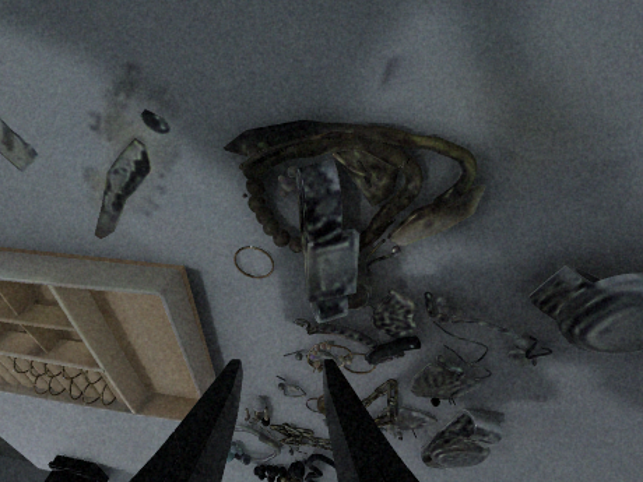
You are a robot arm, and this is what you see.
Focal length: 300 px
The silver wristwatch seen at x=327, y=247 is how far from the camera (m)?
Estimated at 0.130 m.
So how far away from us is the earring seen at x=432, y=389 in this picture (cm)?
Roughly 21.3 cm.
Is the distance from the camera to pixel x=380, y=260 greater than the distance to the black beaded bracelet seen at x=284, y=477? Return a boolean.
false
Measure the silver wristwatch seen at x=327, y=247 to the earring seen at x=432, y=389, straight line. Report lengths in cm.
Roughly 14.4 cm in a straight line.
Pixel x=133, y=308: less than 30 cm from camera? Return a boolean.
true
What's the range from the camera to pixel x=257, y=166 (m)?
That's 0.123 m.
